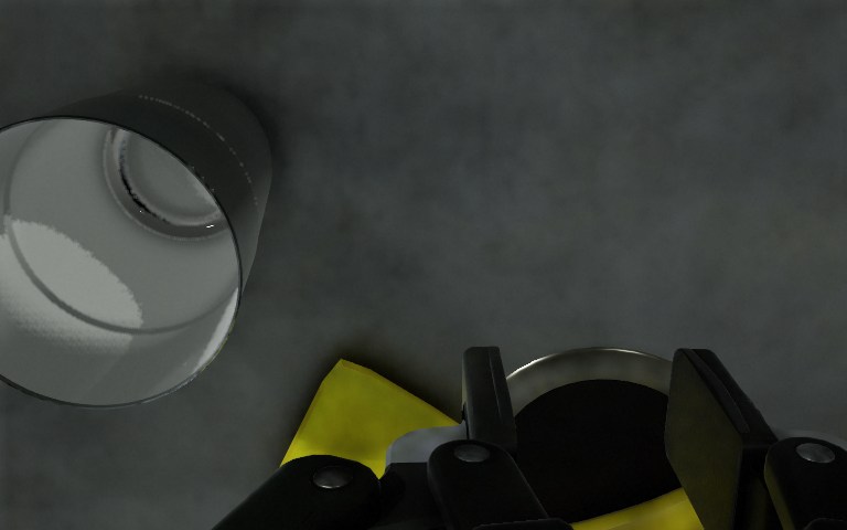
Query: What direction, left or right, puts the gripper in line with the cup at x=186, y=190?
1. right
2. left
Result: 2.
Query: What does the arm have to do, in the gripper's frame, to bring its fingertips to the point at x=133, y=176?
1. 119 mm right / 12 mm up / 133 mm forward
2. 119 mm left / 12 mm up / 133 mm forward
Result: 2.
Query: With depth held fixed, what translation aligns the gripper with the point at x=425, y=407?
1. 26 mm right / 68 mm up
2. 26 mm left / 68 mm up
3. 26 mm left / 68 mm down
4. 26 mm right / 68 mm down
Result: 3.
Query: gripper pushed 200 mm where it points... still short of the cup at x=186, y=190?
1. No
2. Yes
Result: 1.
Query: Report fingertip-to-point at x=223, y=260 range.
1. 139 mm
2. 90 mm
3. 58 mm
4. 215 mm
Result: 1.
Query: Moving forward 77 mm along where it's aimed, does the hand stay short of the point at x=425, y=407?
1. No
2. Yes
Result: 2.
